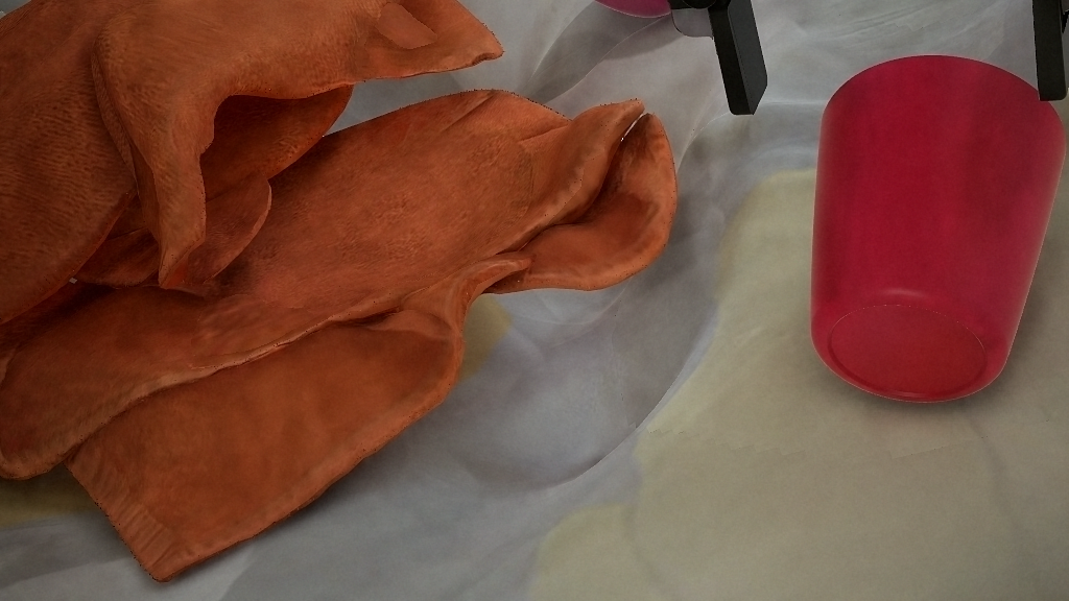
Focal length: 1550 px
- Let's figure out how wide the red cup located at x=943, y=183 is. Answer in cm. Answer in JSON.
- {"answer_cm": 6.7}
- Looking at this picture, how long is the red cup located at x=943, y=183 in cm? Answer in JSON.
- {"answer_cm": 10.4}
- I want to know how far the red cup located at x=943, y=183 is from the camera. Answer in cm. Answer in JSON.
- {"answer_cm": 44.3}
